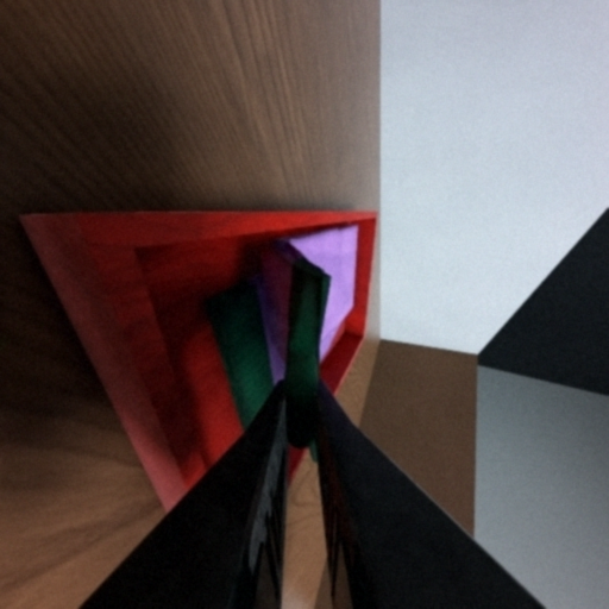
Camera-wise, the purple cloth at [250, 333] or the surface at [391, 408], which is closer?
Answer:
The closer one is the purple cloth at [250, 333].
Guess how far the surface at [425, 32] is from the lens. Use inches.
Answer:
11.2 in, roughly.
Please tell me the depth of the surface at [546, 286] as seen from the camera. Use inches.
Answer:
Estimated at 47.0 in.
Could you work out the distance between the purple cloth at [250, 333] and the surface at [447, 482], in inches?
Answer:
About 34.8 in apart.
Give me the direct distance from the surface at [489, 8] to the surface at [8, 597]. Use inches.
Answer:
The distance is about 22.7 in.
